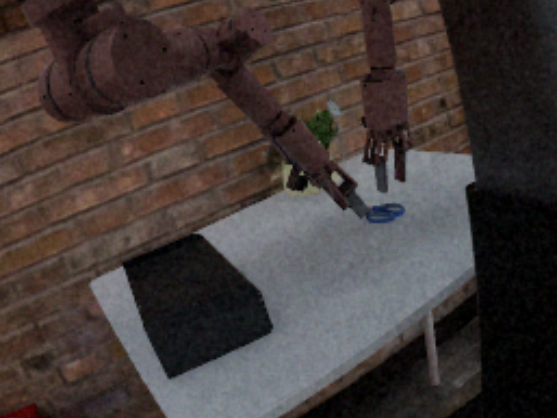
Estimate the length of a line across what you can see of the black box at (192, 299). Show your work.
Real size ≈ 14.2 cm
Edges: (143, 322), (246, 276)
Size in the image = √((246 - 143)² + (322 - 276)²) = 113 px
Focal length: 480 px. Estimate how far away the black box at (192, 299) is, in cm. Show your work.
Distance from the camera = focal length · real size / size in the image = 480 · 14.2 / 113 = 60.3 cm
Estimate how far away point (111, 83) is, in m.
0.342
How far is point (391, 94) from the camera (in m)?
0.717
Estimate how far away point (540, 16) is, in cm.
28.5
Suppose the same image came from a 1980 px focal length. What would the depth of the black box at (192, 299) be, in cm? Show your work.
Distance from the camera = focal length · real size / size in the image = 1980 · 14.2 / 113 = 248.8 cm
